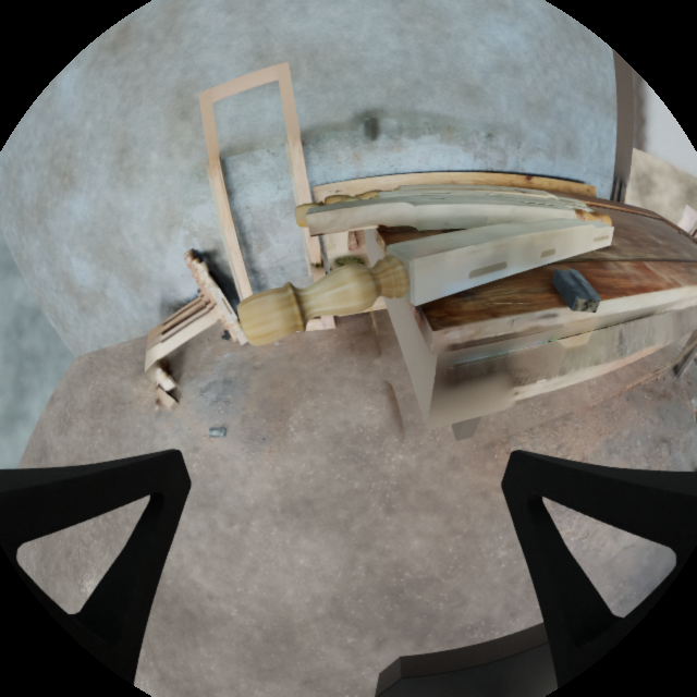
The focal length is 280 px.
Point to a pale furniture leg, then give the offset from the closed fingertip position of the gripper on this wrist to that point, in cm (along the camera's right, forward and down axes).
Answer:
(471, 257), offset (16.7, 26.4, -16.0)

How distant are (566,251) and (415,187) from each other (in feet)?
1.412

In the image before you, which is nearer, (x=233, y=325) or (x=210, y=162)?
(x=210, y=162)

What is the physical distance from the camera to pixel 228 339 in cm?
168.5

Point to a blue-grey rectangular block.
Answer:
(575, 282)

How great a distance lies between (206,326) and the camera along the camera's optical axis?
5.348 feet

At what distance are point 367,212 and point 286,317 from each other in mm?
376

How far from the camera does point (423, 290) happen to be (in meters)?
0.337

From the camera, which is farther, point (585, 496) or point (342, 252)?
point (342, 252)

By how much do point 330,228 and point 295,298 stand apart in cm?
34.5

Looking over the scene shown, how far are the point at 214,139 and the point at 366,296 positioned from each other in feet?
4.756

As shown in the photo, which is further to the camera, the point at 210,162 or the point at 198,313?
the point at 198,313

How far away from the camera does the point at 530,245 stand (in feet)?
1.194

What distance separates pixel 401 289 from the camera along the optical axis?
33.0 centimetres

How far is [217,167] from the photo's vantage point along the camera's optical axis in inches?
43.97

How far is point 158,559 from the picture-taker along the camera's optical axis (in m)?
0.046

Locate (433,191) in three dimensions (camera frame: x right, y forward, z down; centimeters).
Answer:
(21.9, 60.5, -40.4)

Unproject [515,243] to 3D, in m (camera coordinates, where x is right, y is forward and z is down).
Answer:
(0.257, 0.349, -0.162)

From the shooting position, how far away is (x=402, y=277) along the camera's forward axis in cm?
32.1
